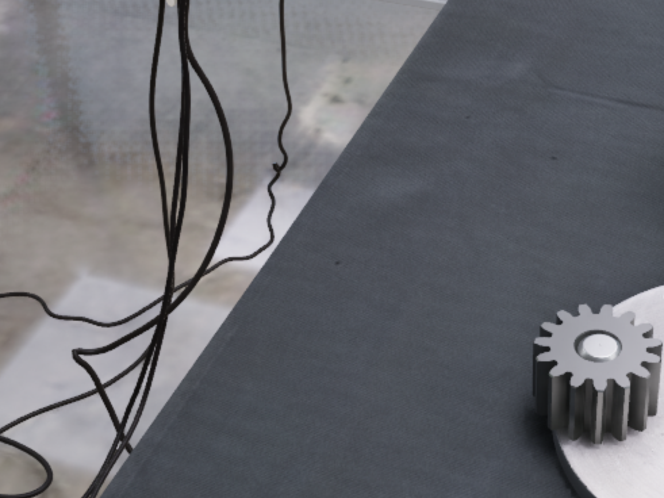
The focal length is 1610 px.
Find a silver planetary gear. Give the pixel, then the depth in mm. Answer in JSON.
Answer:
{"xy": [568, 398], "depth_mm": 528}

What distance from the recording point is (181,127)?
1.605 m

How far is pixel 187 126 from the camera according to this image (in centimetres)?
155.6

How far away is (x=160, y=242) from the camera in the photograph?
2070 millimetres

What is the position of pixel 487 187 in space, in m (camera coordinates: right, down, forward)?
(0.063, -0.025, 0.653)

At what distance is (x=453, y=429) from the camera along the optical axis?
0.550 m

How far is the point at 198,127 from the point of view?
2.263m

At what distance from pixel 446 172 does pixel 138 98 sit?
5.611 ft

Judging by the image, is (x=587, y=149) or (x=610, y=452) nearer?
(x=610, y=452)

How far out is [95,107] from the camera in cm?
231.9

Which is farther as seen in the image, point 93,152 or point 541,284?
point 93,152

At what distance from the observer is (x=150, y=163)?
220.5 cm

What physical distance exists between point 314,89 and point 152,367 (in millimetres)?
725

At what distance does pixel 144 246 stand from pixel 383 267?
57.90 inches

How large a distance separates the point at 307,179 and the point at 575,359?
1.637 meters

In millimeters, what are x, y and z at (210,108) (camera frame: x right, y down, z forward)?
(-174, -200, 2297)

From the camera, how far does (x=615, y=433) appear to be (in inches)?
20.82

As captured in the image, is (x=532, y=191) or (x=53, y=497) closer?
(x=532, y=191)
